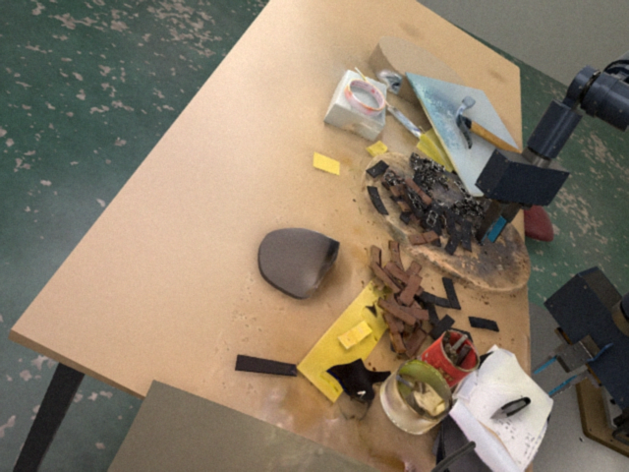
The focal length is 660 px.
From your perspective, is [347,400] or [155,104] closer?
[347,400]

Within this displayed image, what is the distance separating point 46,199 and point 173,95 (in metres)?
0.686

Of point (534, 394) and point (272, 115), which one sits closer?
point (534, 394)

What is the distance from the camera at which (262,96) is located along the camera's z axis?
47.83 inches

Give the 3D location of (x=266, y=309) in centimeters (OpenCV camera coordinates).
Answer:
(-6.5, 10.0, 89.2)

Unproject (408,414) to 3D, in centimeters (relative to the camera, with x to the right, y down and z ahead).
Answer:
(12.2, 23.1, 85.0)

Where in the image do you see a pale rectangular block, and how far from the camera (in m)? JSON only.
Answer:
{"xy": [337, 107], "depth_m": 1.232}

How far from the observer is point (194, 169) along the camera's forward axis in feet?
3.282

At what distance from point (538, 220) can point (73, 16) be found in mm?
1915

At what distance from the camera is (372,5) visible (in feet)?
5.694

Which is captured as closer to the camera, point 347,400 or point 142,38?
point 347,400

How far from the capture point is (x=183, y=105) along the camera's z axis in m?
2.232

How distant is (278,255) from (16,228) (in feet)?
3.142

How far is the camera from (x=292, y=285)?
3.033 feet

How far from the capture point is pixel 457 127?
141.8 cm

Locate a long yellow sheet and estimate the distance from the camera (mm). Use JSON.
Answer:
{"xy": [363, 305], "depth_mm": 982}

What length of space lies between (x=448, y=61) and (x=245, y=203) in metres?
0.957

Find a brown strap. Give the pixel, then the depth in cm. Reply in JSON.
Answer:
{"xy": [385, 279], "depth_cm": 102.1}

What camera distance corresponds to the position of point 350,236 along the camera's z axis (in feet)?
3.531

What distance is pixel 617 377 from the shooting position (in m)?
0.804
